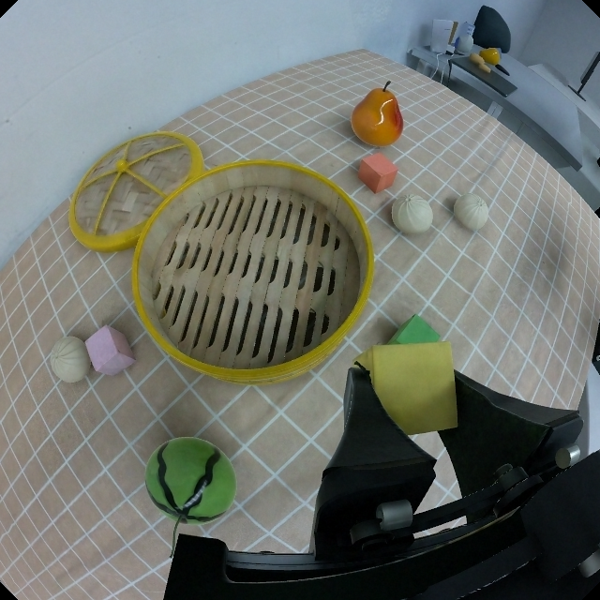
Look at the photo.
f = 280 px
Give me the range from the camera to the bun near (405, 216). Use mm.
299
For this image, determine the depth of the spot at (56, 127). Use mm.
247
How far off is the pale pink cube near (104, 350) from whoever took this picture? Use mm.
225
How much is the distance from the green watermelon near (191, 484) to the pale pink cube near (104, 350)? Use mm.
154
For this image, determine the depth of the spot at (257, 110). Use mm.
409
Straight-line distance, the bun near (405, 216) to the orange pear near (380, 127)? Use mm.
149
